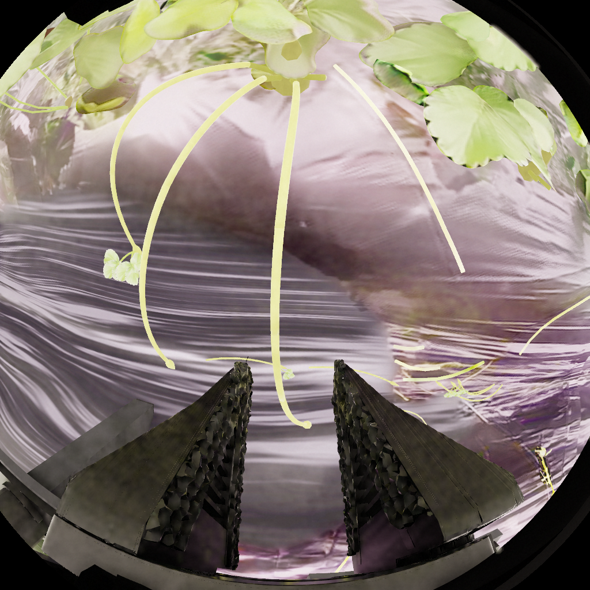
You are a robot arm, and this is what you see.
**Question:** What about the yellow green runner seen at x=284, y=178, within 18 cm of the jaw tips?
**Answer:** yes

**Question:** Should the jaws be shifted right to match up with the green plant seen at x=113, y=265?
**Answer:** no

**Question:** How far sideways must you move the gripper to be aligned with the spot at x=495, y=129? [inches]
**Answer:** 4.6 in to the right, roughly.

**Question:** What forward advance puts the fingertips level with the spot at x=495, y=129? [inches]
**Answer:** About 1.8 in along the axis.

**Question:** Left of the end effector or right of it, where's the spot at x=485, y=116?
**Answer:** I'd say right.

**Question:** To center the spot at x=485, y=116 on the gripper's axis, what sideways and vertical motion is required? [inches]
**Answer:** The alignment correction needed for the spot at x=485, y=116 in the gripper's frame is 4.5 in to the right and 5.0 in up.

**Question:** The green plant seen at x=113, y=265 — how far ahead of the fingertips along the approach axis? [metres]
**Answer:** 0.090 m or so.

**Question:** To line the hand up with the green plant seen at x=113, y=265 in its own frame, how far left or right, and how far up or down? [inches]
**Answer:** Shift 5.8 in to the left and 0.7 in up.

